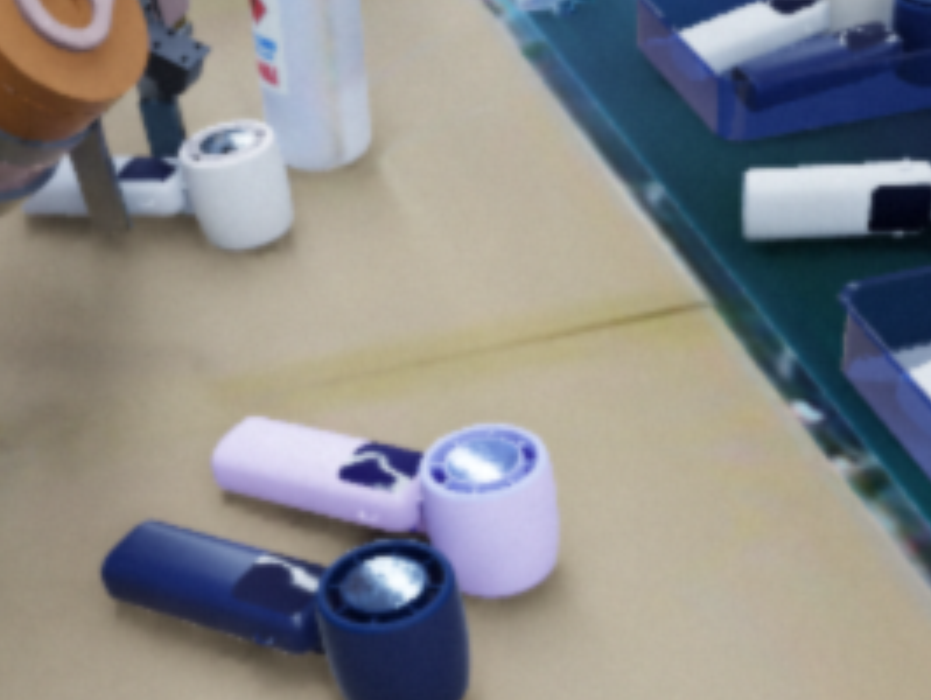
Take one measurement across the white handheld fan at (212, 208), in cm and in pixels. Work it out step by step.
Actual size: about 6.4 cm
Opposite edges: (189, 136), (225, 248)
Size in pixels = sqrt((225 - 189)^2 + (248 - 136)^2) = 118 px
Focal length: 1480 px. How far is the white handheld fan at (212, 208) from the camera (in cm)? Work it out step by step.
Depth = focal length * actual size / size in pixels = 1480 * 6.4 / 118 = 80.3 cm
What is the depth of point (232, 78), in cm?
100.2
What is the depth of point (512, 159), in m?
0.910
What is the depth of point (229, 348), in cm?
77.0
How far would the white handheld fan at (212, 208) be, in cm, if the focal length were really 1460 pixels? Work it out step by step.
Depth = focal length * actual size / size in pixels = 1460 * 6.4 / 118 = 79.2 cm
